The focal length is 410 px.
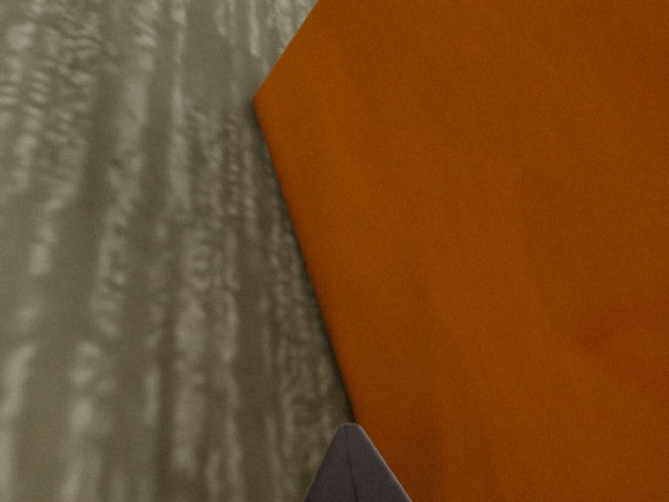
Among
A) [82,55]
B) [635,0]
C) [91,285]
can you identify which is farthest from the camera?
[82,55]

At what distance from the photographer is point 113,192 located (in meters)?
0.154

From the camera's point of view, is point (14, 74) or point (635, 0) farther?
point (14, 74)

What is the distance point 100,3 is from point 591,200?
0.218 metres

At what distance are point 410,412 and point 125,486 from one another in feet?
0.315

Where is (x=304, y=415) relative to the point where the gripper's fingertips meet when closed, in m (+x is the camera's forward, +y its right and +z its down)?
(0.081, -0.015, 0.026)

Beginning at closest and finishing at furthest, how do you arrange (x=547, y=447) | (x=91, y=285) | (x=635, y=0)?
(x=635, y=0), (x=547, y=447), (x=91, y=285)

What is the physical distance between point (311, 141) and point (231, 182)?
0.042m

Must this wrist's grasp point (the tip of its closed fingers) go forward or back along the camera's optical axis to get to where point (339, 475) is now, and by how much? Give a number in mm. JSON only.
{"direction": "back", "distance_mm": 25}

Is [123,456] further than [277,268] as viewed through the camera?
No

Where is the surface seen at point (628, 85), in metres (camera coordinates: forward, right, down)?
(0.097, 0.070, -0.039)

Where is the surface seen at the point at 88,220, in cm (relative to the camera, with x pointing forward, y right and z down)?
(14.4, -8.7, -1.1)

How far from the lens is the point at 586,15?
0.102 m

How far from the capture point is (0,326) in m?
0.117

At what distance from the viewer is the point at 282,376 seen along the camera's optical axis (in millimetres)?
165

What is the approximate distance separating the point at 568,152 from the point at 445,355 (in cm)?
7.3

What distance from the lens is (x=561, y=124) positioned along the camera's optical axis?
0.108 m

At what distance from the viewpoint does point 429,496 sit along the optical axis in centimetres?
14.8

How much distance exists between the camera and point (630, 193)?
0.098 m

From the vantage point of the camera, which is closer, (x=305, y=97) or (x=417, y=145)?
(x=417, y=145)

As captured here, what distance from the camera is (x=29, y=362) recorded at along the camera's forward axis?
0.118 m

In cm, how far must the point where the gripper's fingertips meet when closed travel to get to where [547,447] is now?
6.9

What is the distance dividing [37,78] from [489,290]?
18.1cm

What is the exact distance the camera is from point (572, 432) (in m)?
0.111

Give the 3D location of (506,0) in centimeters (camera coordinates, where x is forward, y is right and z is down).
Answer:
(11.7, 4.9, -7.2)

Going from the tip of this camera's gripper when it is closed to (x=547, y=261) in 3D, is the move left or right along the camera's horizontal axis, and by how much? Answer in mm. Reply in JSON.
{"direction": "right", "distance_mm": 56}
